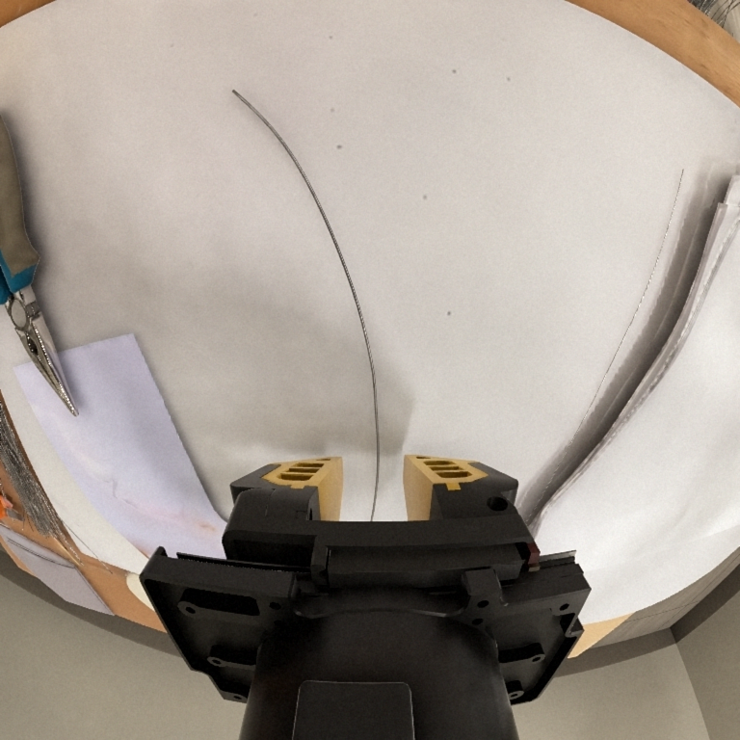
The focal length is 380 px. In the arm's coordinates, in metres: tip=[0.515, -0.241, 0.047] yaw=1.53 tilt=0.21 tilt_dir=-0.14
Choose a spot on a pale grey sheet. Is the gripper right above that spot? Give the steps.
Pale grey sheet: pixel (32, 551)
Going straight down, the gripper lands at: (374, 454)
Offset right in the picture ≈ -0.386 m
Offset up in the picture ≈ -0.196 m
Picture right, in the arm's axes = (cos(yaw), sin(yaw)) = (cos(1.53), sin(1.53)) = (0.041, 0.999)
Picture up, in the arm's axes = (-sin(yaw), cos(yaw)) = (-0.999, 0.041)
Move = offset right * picture right + offset up * picture up = -0.386 * (0.041, 0.999) + (-0.196) * (-0.999, 0.041) = (0.180, -0.394) m
Target = tip + move = (0.515, -0.241) + (0.180, -0.394) = (0.695, -0.635) m
Distance to move = sqrt(0.180^2 + (-0.394)^2) = 0.433 m
Lined up (within 0.02 m)? 0.433 >= 0.02, so no
